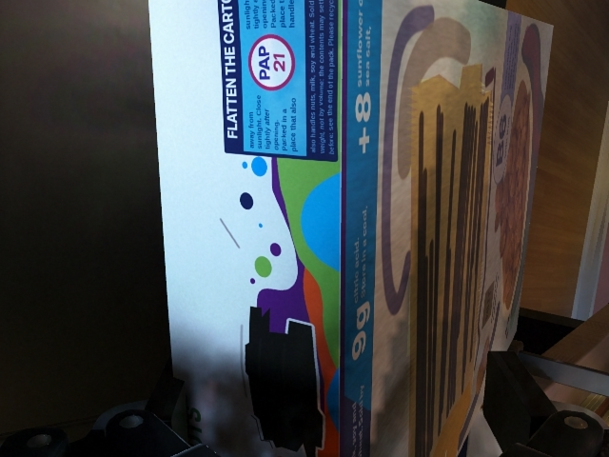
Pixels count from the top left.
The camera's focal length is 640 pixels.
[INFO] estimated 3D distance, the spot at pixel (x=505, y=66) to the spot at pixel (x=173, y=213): 17 cm
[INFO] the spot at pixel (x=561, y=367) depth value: 51 cm
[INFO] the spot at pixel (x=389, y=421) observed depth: 18 cm
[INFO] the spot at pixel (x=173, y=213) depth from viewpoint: 16 cm
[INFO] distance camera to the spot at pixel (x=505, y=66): 26 cm
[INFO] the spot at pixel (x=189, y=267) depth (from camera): 16 cm
